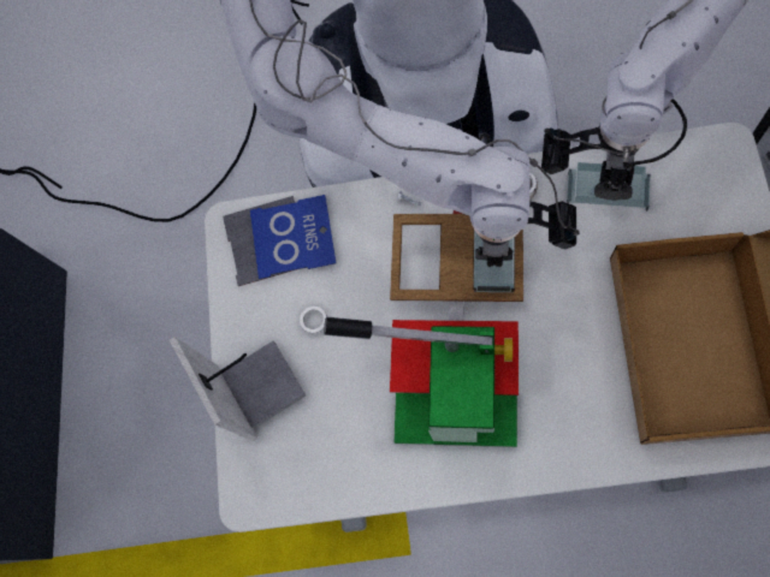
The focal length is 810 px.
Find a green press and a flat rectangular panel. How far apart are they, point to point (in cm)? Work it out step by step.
Green press: pixel (465, 363), depth ≈ 118.8 cm
Flat rectangular panel: pixel (288, 235), depth ≈ 147.5 cm
Offset in the image plane ≈ 35.8 cm
Depth offset = 147.5 - 118.8 = 28.7 cm
Straight-line distance = √(offset in the image plane² + depth offset²) = √(35.8² + 28.7²) = 45.9 cm
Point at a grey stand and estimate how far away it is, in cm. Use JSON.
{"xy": [250, 378], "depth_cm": 139.1}
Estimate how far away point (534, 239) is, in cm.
142.6
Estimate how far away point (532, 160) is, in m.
1.100
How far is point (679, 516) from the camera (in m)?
1.884
